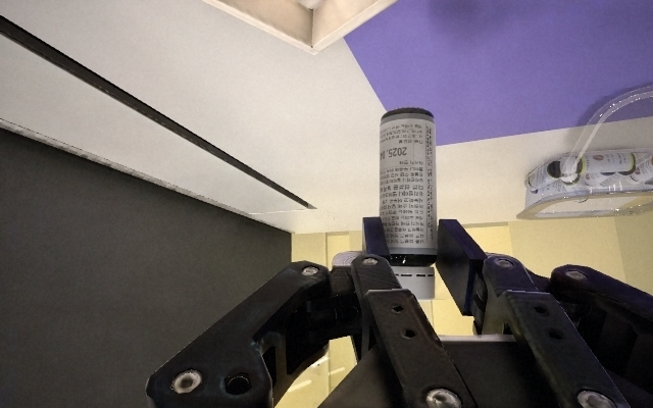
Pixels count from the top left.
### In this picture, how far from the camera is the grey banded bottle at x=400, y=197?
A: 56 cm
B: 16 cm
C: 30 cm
B: 16 cm

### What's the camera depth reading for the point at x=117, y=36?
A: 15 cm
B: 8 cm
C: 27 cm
C: 27 cm

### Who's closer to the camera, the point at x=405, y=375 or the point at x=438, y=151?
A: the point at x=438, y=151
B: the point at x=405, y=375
B: the point at x=405, y=375

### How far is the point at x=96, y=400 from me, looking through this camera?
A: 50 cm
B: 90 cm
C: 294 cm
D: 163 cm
A: 50 cm

